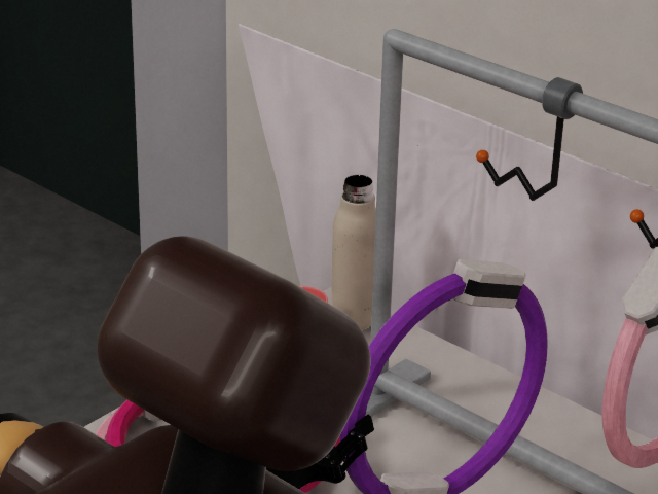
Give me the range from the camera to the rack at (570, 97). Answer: It's roughly 1.73 m from the lens.
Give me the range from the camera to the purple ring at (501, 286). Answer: It's roughly 1.69 m from the lens.
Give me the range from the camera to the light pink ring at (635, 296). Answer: It's roughly 1.64 m from the lens.
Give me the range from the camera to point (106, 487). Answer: It's roughly 1.18 m from the lens.
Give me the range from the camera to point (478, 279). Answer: It's roughly 1.67 m from the lens.
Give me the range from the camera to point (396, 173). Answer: It's roughly 1.96 m from the lens.
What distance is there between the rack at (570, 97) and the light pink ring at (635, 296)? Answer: About 0.23 m, straight-line.
